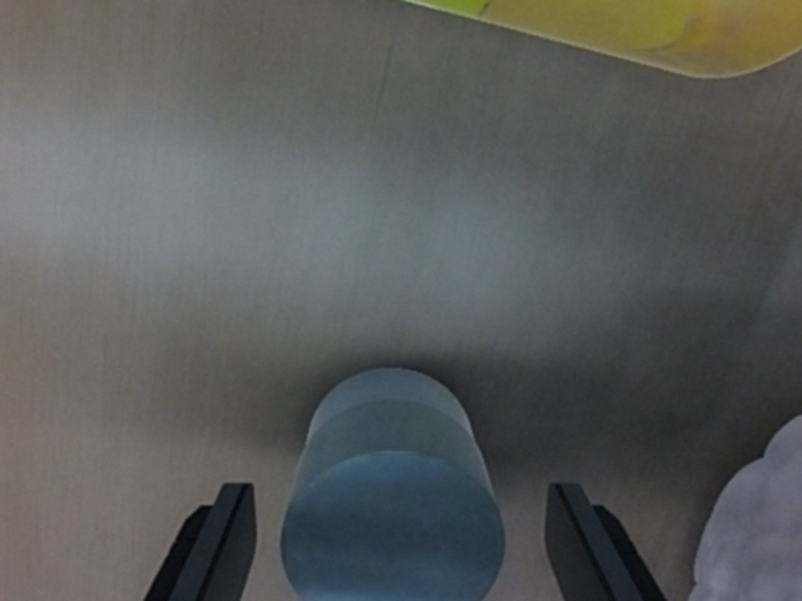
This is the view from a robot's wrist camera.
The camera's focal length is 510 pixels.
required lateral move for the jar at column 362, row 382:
left
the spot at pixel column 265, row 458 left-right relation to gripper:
left
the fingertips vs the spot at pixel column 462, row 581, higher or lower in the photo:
higher
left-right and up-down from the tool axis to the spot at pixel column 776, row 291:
right 11.4cm, then up 5.0cm
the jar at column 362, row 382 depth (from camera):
14.9cm
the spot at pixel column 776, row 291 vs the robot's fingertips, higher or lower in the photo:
higher
